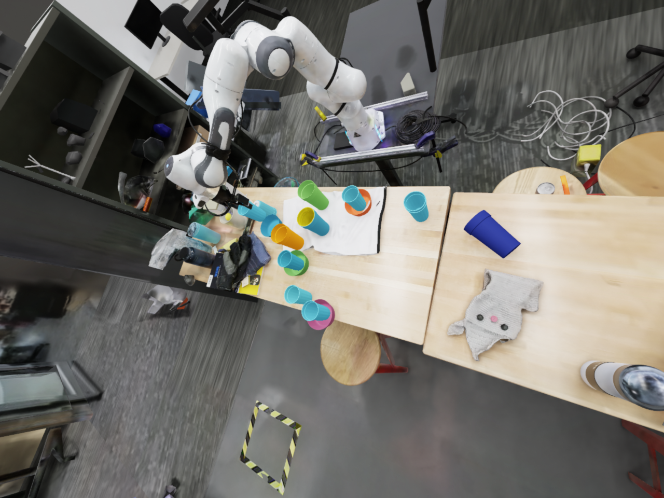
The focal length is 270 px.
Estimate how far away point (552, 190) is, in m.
1.018
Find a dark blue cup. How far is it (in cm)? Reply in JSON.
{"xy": [494, 233], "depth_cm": 83.5}
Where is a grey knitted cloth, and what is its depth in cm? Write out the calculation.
Pixel: (499, 312)
Edge pixels: (471, 352), (519, 276)
Apparent size = √((519 − 471)² + (352 − 276)²) = 90 px
Real size ≈ 27.2 cm
Distance from the camera = focal length × real size ÷ apparent size = 270 × 27.2 ÷ 90 = 81.6 cm
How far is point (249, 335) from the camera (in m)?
2.580
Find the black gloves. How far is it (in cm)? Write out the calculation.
Pixel: (240, 256)
Edge pixels: (228, 290), (244, 233)
Apparent size = √((244 − 228)² + (290 − 233)²) = 59 px
Real size ≈ 29.6 cm
Distance from the camera = focal length × real size ÷ apparent size = 270 × 29.6 ÷ 59 = 135.5 cm
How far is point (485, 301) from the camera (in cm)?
83.5
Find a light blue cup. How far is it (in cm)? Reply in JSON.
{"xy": [348, 194], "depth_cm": 112.6}
